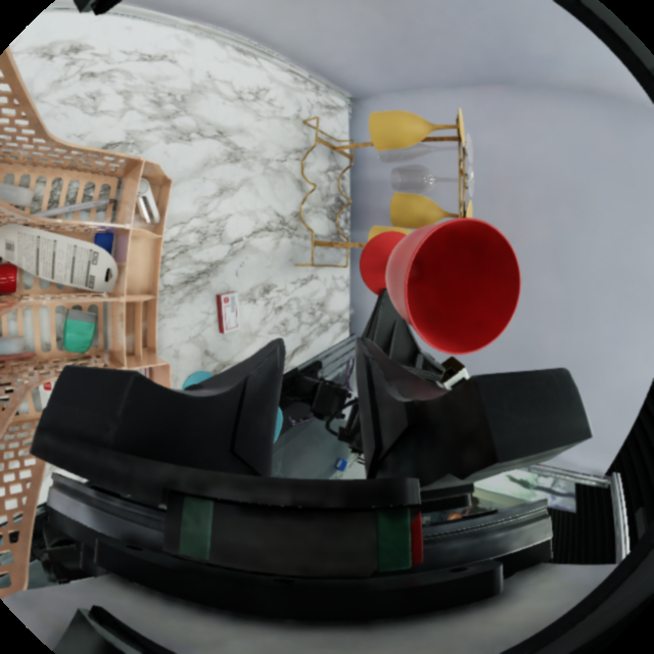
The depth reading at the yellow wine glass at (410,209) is 56.1 centimeters.
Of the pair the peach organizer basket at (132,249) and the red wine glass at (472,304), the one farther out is the peach organizer basket.
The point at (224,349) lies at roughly 51.3 centimeters from the camera.
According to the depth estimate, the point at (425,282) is 25.5 centimeters from the camera.
